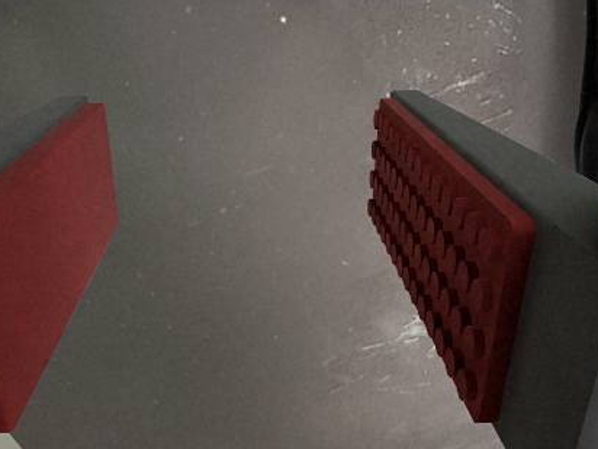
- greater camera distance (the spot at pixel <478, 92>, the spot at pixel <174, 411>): spot at pixel <174, 411>
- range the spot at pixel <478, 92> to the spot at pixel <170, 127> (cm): 10
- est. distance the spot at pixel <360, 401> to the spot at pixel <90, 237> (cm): 17
